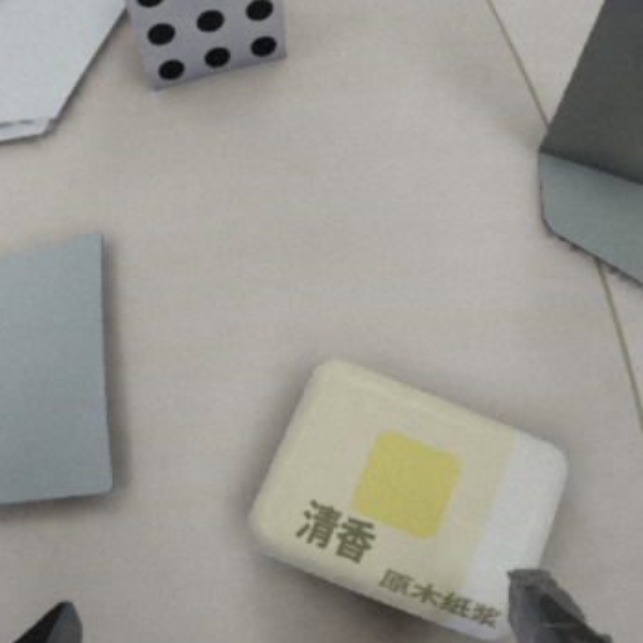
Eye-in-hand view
Along the viewing direction, how far away is the grey flat plate at (10, 358)? In centimeters, please. Round it. Number only.
=> 17
From the camera, how far is point (352, 538)? In centimeters, please. Round it. Number only.
=> 12
How far off is point (387, 242) from whoever took this picture? In centimeters, please. Round it. Number only.
=> 19
in the picture how much farther away point (113, 70) is than point (559, 518)
In centimeters, please. Round it. Number only.
=> 8
